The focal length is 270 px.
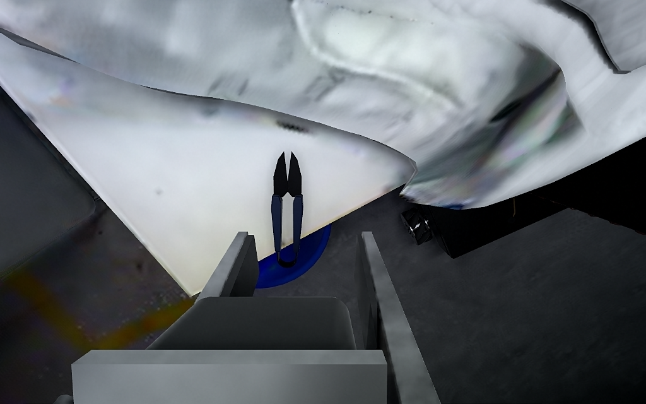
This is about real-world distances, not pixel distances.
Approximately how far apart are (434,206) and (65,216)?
1334mm

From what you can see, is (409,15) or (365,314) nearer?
(365,314)

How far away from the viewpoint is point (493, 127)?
187 millimetres

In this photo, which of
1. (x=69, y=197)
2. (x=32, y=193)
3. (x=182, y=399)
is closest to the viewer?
(x=182, y=399)

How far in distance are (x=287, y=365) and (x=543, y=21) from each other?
0.247m

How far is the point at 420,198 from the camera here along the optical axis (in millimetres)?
232

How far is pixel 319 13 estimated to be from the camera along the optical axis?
147 millimetres

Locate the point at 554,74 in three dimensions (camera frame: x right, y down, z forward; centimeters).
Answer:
(15.1, -8.3, 17.3)

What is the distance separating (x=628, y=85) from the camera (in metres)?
0.205

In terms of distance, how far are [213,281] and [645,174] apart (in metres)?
0.650

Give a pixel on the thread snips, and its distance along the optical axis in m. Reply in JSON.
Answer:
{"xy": [294, 180], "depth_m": 0.228}

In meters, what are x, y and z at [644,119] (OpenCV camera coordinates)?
(0.253, -0.065, 0.209)

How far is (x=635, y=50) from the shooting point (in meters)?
0.190

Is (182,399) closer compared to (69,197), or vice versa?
(182,399)

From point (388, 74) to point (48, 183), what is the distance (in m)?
1.307

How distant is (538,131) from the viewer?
198 mm

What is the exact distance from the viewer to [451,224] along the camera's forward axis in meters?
0.986

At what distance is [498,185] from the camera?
221mm
